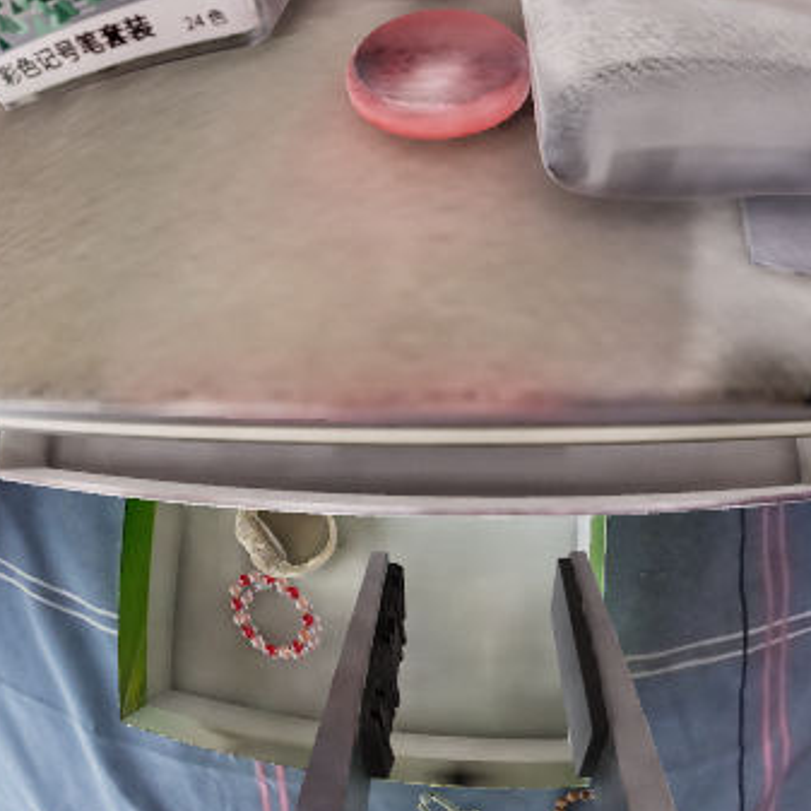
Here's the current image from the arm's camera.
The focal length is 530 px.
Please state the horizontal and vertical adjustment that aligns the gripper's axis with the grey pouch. 0.061m right, 0.123m up.
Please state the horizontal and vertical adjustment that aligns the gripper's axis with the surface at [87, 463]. 0.125m left, 0.013m up.
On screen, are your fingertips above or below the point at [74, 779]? Above.
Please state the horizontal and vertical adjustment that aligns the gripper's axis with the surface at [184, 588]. 0.200m left, 0.163m down.
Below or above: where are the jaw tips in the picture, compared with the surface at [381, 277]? Below.
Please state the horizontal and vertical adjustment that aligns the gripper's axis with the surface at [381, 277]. 0.022m left, 0.068m up.
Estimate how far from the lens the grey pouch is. 0.097m.
